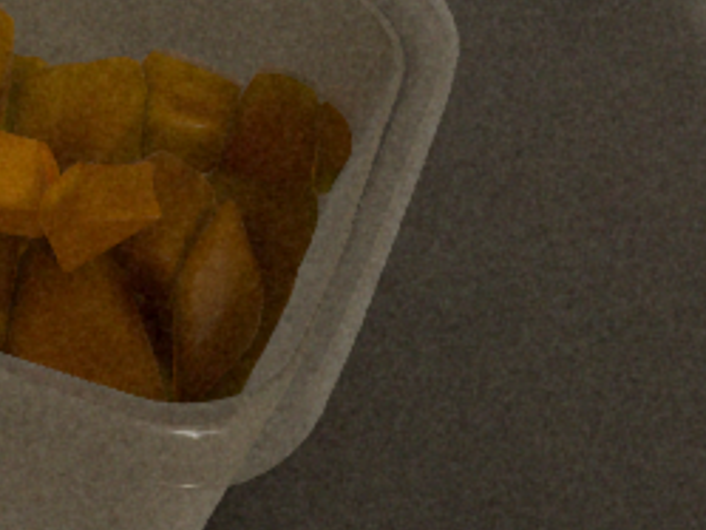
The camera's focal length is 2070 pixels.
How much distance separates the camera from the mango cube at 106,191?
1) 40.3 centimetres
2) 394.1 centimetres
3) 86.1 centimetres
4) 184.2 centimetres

1

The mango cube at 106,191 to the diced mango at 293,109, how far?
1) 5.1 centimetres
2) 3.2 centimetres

1

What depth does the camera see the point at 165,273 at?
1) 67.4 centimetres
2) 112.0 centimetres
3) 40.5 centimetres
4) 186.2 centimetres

3

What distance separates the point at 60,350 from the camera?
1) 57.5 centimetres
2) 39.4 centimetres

2

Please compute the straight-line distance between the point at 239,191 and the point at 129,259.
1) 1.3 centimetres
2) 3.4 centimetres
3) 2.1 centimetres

2

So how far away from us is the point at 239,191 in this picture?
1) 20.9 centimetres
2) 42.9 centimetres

2

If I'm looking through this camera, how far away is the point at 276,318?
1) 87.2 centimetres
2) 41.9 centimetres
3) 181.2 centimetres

2

